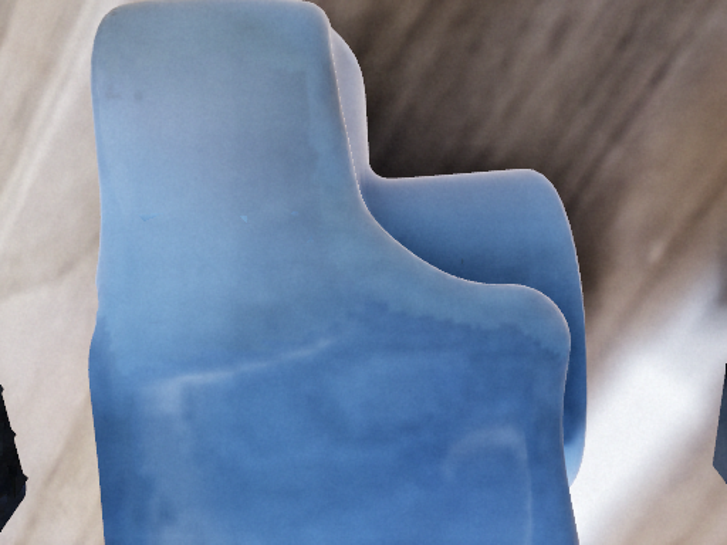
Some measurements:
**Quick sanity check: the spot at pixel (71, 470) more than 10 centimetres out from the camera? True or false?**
true

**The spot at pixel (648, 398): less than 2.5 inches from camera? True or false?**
false

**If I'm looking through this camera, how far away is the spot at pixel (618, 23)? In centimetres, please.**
Its depth is about 9.3 centimetres.

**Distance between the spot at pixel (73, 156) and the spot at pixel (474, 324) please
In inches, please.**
My estimate is 3.7 inches.

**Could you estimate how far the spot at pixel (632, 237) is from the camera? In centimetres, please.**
Depth: 9.5 centimetres.

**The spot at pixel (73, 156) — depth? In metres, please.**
Roughly 0.120 metres.

